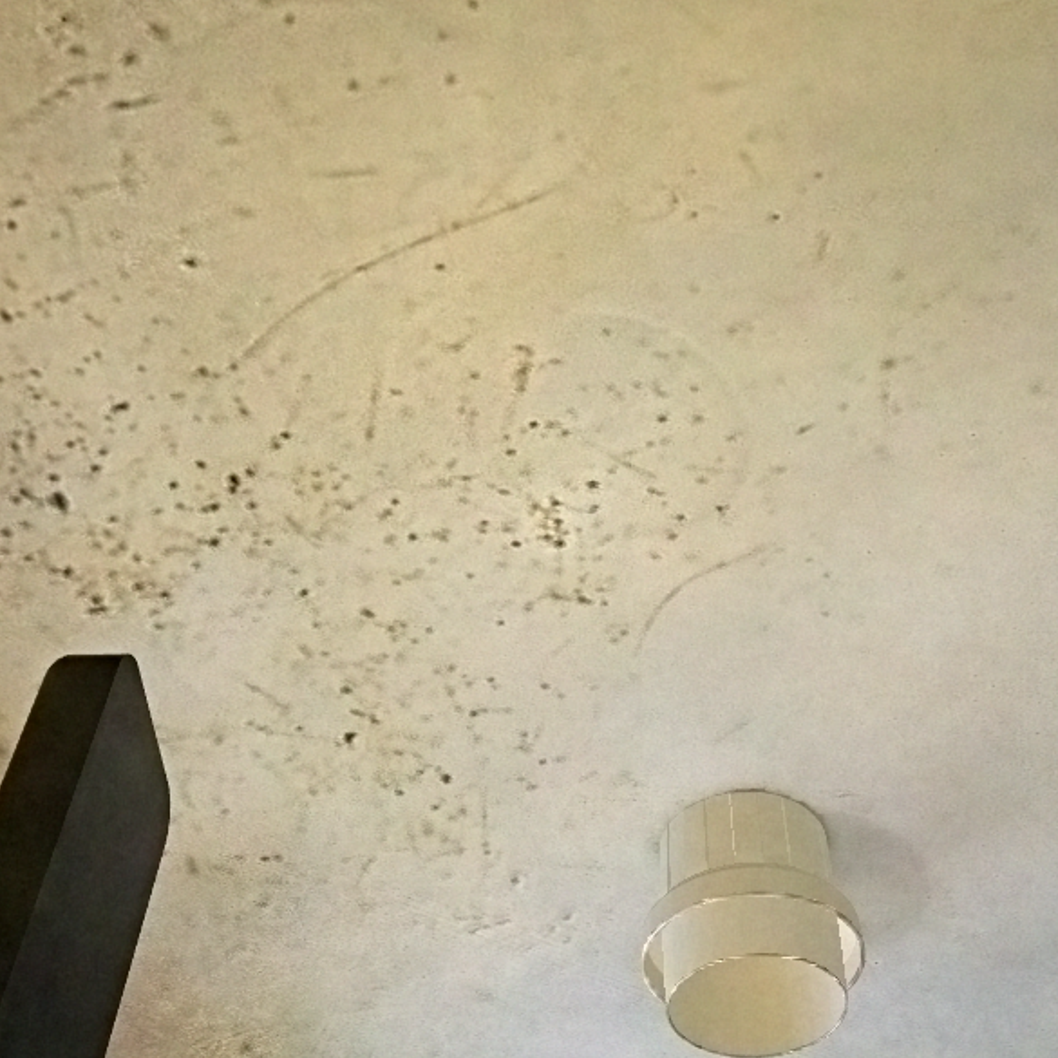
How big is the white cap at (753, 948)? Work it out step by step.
Actual size ≈ 8.6 cm
Endpoints: (753, 792), (753, 1057)
Size in the image = 1057 − 792 = 265 px
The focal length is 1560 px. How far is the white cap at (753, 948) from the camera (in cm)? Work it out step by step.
Depth = focal length × actual size ÷ size in the image = 1560 × 8.6 ÷ 265 = 50.6 cm
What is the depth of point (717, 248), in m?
0.397
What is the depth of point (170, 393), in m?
0.423
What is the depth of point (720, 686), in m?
0.496
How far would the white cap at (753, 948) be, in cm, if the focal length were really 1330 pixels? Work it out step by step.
Depth = focal length × actual size ÷ size in the image = 1330 × 8.6 ÷ 265 = 43.2 cm
